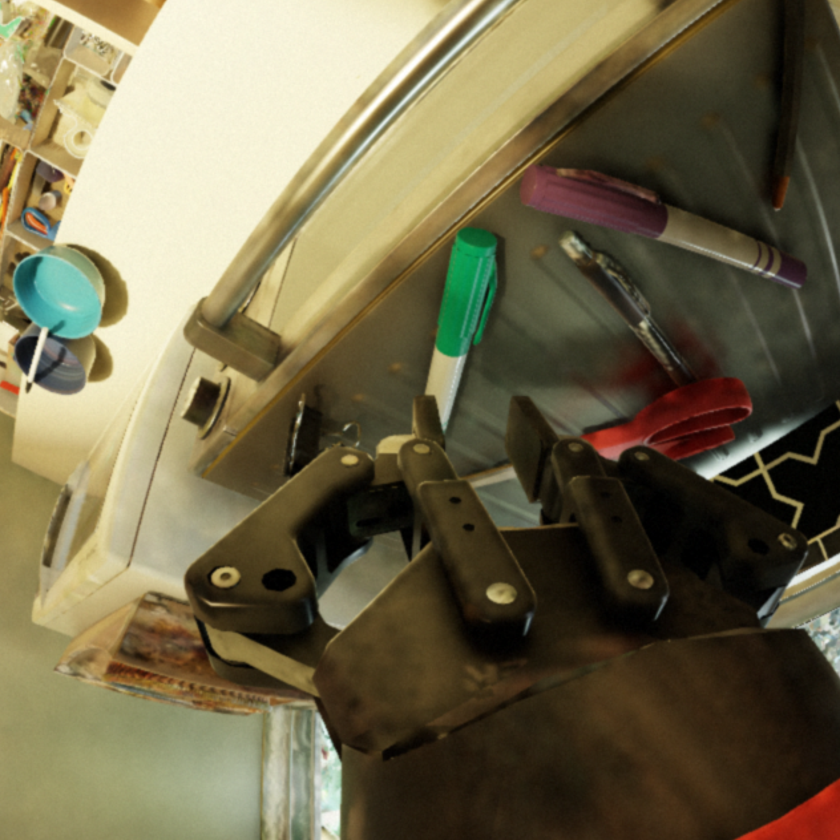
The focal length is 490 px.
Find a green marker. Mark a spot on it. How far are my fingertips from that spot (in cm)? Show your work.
Where the fingertips would meet: pixel (468, 420), depth ≈ 17.2 cm
Green marker: pixel (469, 258), depth ≈ 16.4 cm
Ahead = object depth - fingertip depth = 16.4 - 17.2 = -0.8 cm
Right of the fingertips ≈ 0.0 cm
Down from the fingertips ≈ -5.7 cm
Total distance = sqrt(ahead^2 + right^2 + down^2) = sqrt((-0.8)^2 + 0.0^2 + (-5.7)^2) = 5.8 cm
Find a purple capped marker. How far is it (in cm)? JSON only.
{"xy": [581, 190], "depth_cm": 14.4}
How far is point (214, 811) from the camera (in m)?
0.650
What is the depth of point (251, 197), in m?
0.412
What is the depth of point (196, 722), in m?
0.748
